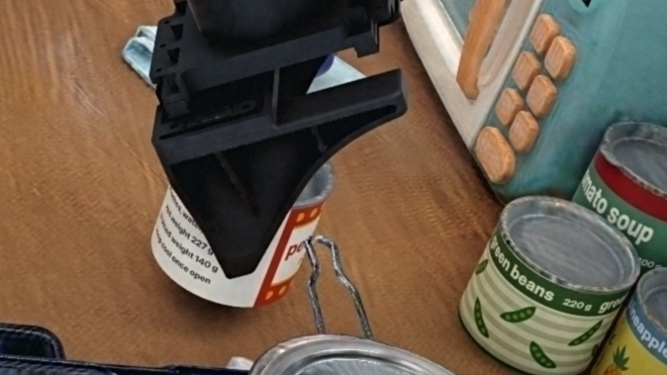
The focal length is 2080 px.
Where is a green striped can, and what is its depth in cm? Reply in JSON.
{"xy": [535, 343], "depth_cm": 94.7}
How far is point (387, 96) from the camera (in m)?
0.798
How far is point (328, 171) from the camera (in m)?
0.891
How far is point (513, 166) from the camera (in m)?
1.044
